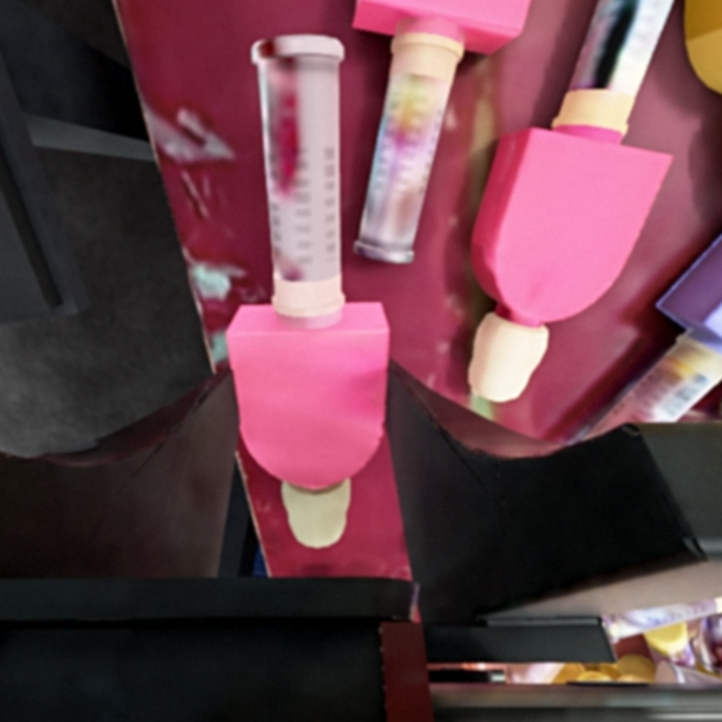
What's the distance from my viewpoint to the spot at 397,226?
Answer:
I'd estimate 158 mm.
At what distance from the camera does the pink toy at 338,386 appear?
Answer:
140 mm from the camera.
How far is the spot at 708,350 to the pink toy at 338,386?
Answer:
Straight line: 158 mm.
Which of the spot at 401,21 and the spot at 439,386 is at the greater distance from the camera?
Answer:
The spot at 439,386 is further.
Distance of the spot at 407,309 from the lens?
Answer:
About 195 mm from the camera.
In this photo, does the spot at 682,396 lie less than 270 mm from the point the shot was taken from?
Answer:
Yes.
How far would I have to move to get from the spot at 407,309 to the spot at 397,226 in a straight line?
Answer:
That's roughly 45 mm.
